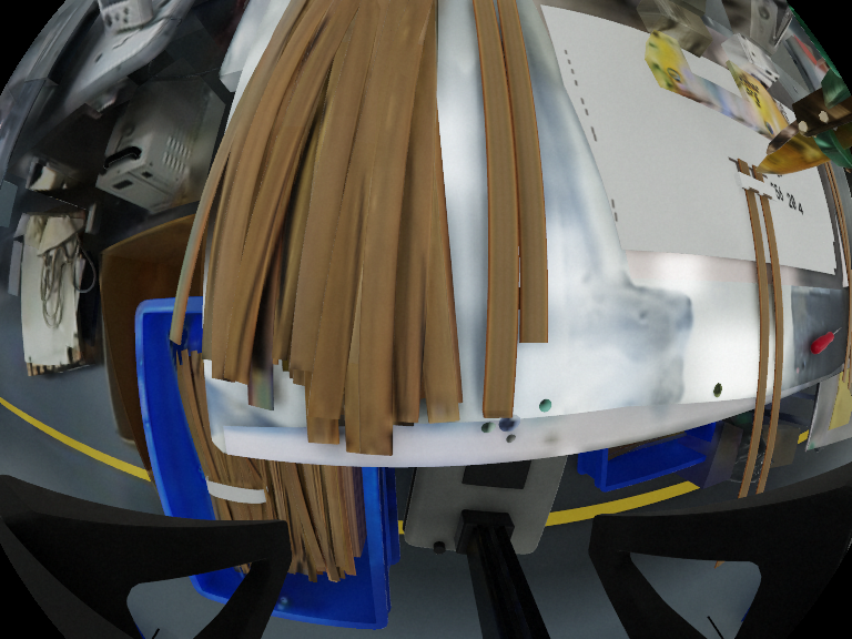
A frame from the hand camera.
(1) How far to the side of the end effector does the brown stick @ (327, 193) lie (centimeters)?
Solution: Close to 5.9 cm left.
(2) How far does the hand need to go straight ahead to be even with pixel (276, 395) (centimeters)?
Solution: Roughly 10.6 cm.
(3) the move, not forward, that aims the claw at pixel (707, 235) (centimeters)?
Solution: Move 21.7 cm right and 14.5 cm up.
